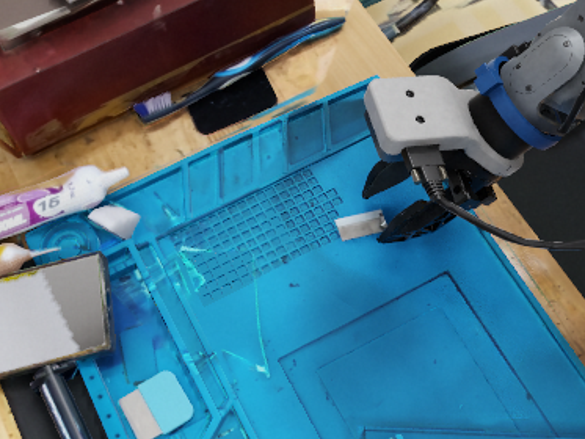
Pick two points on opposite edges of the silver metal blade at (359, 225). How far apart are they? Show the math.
Actual size ≈ 3.5 cm
Opposite edges: (338, 230), (385, 219)
Apparent size = √((385 − 338)² + (230 − 219)²) = 48 px
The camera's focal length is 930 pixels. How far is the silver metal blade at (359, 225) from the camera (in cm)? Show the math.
Distance from the camera = focal length × actual size / apparent size = 930 × 3.5 / 48 = 67.8 cm
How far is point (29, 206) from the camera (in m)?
0.679
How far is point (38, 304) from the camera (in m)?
0.650
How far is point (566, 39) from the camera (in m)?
0.548
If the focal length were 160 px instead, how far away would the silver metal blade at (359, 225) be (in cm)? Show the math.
Distance from the camera = focal length × actual size / apparent size = 160 × 3.5 / 48 = 11.7 cm
